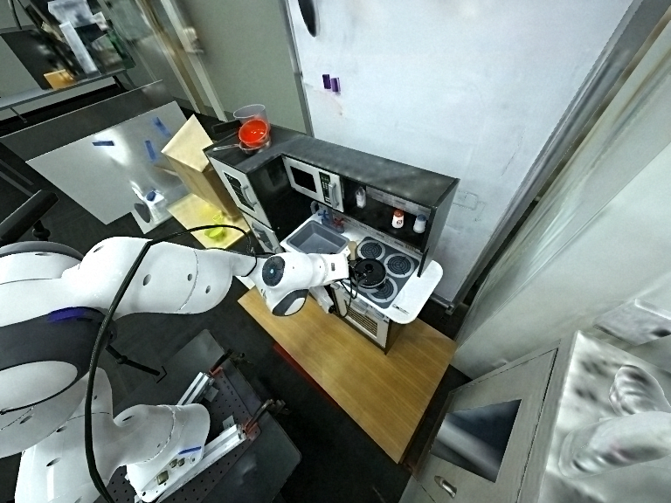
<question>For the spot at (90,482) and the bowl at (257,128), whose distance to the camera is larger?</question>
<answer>The bowl at (257,128) lies farther out.</answer>
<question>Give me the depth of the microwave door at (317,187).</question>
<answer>Maybe 32.4 inches.</answer>
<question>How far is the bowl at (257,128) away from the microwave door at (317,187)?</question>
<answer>They're about 14.0 inches apart.</answer>
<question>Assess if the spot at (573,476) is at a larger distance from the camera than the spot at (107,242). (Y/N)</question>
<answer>Y</answer>
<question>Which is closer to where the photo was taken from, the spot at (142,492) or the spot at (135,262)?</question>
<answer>That would be the spot at (135,262).</answer>
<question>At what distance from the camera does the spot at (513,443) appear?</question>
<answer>Looks like 19.2 inches.</answer>
